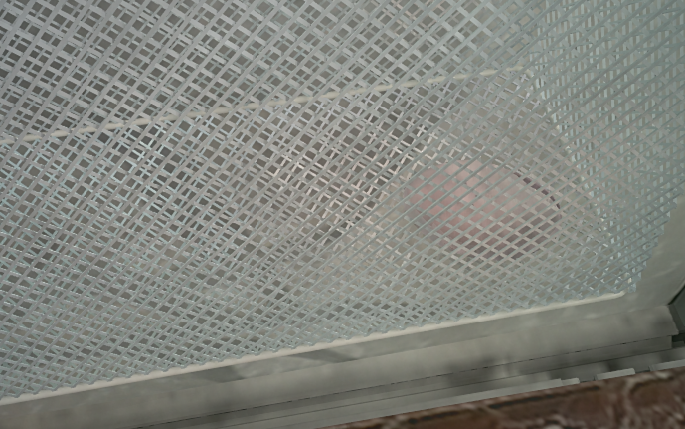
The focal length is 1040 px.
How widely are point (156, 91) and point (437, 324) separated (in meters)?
0.151

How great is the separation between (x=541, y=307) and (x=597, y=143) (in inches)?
3.51

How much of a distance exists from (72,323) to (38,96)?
0.341 ft

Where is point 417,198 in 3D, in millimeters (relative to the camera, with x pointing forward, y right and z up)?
(335, 24, 5)

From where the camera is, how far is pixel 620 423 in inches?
20.43

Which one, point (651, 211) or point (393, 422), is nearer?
point (651, 211)

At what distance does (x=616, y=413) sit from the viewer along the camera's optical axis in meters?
0.522

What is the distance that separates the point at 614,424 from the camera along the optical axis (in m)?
0.519

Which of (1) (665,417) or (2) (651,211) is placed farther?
(1) (665,417)

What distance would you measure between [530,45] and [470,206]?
2.49 inches

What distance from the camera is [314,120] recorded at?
0.730ft

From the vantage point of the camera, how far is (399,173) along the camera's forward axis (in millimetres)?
247

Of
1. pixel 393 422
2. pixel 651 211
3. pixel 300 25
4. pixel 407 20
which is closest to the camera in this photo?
pixel 407 20

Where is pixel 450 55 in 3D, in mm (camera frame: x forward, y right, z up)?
(212, 22, 32)

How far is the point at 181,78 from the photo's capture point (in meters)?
0.204

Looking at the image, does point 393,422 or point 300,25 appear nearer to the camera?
point 300,25

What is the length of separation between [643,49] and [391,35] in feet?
0.357

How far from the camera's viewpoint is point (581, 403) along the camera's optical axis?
52.5cm

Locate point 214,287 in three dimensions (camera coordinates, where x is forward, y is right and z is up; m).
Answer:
(0.277, -0.034, -0.020)

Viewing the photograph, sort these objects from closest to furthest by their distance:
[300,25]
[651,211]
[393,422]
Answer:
[651,211] < [300,25] < [393,422]

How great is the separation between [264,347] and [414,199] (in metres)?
0.068

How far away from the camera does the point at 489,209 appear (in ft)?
1.096

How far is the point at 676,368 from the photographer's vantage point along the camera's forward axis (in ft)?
1.761
